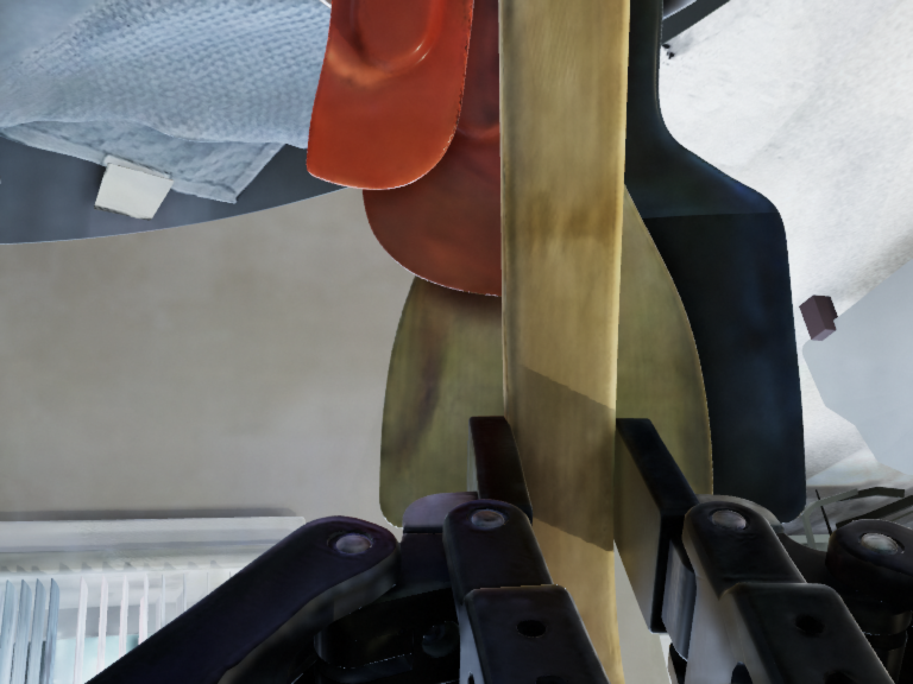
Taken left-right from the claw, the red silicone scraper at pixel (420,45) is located 25 mm to the left.
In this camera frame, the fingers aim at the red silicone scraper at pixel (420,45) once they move up.
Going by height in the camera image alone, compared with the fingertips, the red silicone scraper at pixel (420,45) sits higher.
